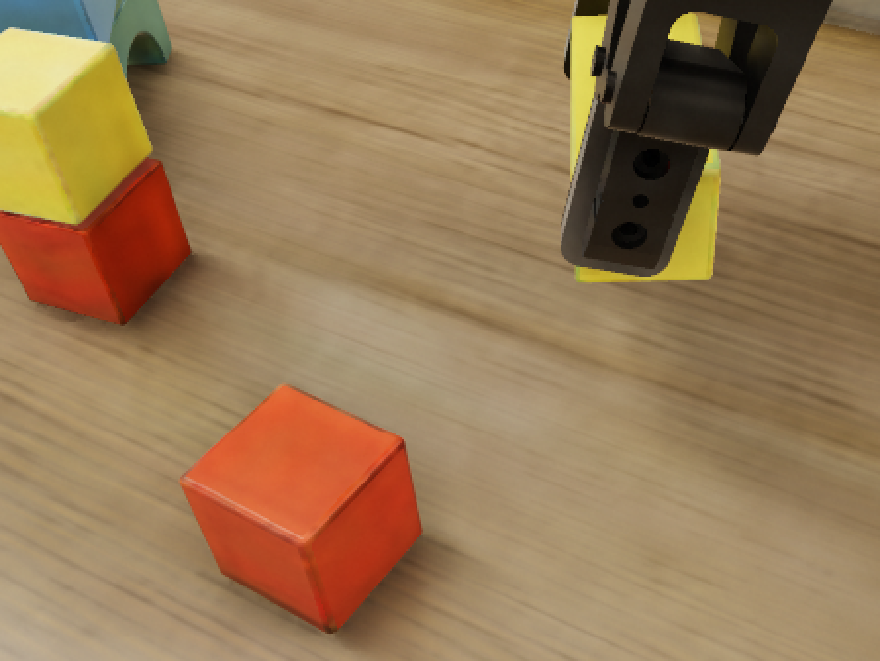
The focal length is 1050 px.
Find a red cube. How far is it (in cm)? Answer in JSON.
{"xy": [306, 530], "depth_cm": 18.2}
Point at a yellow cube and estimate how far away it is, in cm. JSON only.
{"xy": [79, 130], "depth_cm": 23.2}
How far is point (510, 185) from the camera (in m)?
0.30
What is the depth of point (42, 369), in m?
0.25
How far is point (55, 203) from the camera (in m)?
0.23
